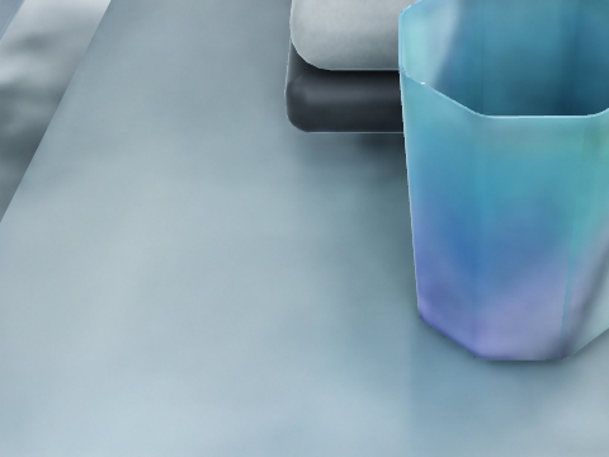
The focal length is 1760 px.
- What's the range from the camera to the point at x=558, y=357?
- 1.58 m from the camera.
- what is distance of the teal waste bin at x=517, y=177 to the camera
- The depth is 1.43 m.
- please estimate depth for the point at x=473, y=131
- That's 1.41 m.
